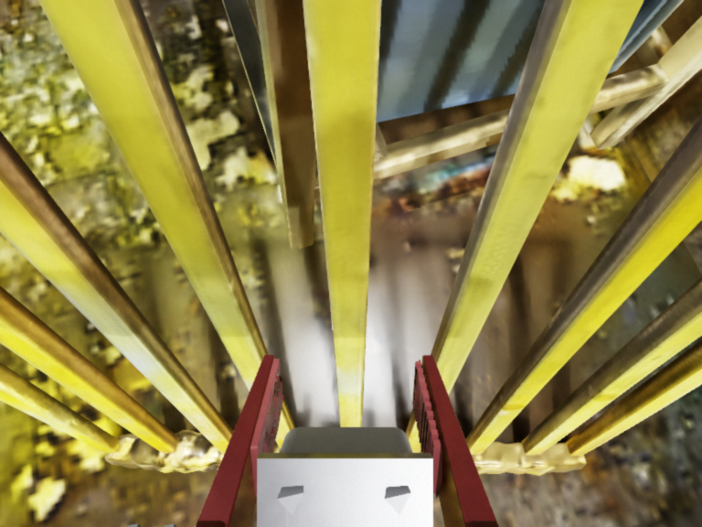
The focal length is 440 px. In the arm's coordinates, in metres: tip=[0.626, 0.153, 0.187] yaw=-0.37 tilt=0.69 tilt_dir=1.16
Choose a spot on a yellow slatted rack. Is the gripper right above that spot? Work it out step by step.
Yellow slatted rack: at (666, 338)
Going straight down, the gripper lands at: (344, 382)
Error right in the image ≈ 0.166 m
Error up in the image ≈ 0.022 m
Image right, in the arm's axes = (cos(yaw), sin(yaw)) = (cos(-0.37), sin(-0.37)) = (0.932, -0.362)
Image up, in the arm's axes = (-sin(yaw), cos(yaw)) = (0.362, 0.932)
Move = error right * image right + error up * image up = 0.166 * (0.932, -0.362) + 0.022 * (0.362, 0.932) = (0.163, -0.040) m
Goal = tip + move = (0.626, 0.153) + (0.163, -0.040) = (0.789, 0.113) m
Length of the move = sqrt(0.163^2 + (-0.040)^2) = 0.168 m
Lined up (within 0.02 m)? 0.168 >= 0.02, so no
